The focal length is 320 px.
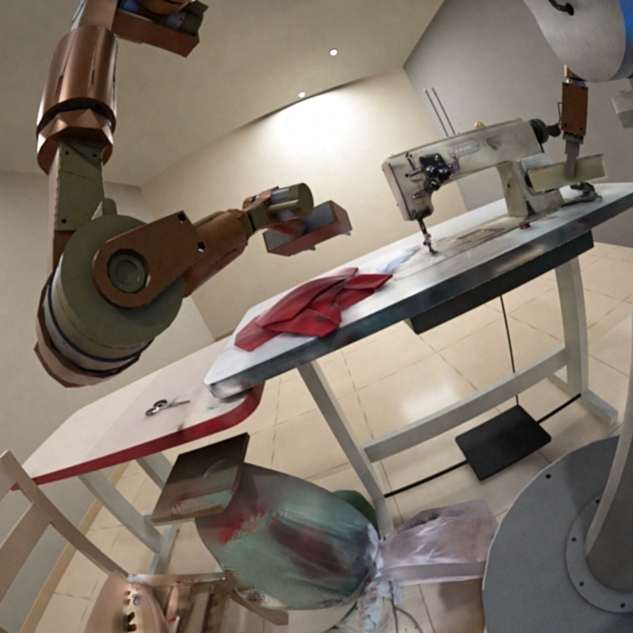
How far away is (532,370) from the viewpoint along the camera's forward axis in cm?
90.7

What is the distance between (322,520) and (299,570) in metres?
0.14

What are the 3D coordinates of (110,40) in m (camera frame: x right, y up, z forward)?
(-0.184, 0.240, 0.161)

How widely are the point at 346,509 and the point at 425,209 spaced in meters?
0.72

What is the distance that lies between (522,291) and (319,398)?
5.800 ft

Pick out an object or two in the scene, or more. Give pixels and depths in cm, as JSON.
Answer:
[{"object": "beige cushion", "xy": [128, 610], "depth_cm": 40.1}, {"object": "red fabric", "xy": [323, 303], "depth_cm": 56.5}, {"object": "beige sewing machine", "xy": [484, 146], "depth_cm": 52.7}, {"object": "green plastic bag", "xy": [285, 561], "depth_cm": 57.3}, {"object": "beige bobbin tray", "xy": [554, 177], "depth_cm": 41.3}]

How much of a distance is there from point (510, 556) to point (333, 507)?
0.43 m

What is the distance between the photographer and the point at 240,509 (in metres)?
0.59

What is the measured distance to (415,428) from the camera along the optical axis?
957mm

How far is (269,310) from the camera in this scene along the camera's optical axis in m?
0.69

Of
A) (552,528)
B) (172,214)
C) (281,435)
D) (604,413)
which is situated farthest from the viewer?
(281,435)

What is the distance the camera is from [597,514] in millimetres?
263

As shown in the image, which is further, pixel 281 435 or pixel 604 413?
pixel 281 435

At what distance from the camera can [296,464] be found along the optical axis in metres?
1.38

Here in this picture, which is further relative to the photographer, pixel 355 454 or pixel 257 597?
pixel 355 454

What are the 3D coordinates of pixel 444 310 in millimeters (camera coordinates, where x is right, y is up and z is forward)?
(244, 11, 575)

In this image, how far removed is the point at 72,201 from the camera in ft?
0.47

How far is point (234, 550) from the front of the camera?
1.842 feet
